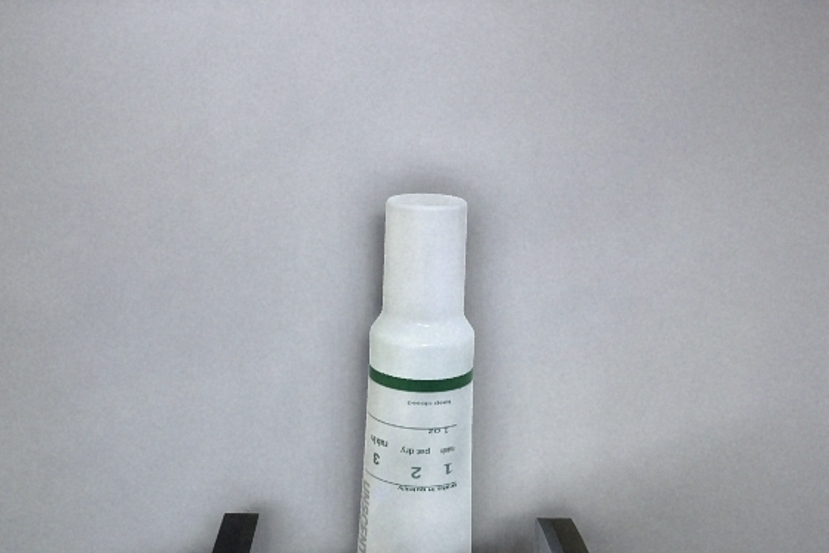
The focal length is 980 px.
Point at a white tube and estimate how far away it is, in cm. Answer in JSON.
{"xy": [410, 447], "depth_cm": 20.0}
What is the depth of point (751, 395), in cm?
22.1
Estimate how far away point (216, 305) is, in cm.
21.7
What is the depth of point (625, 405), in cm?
22.2
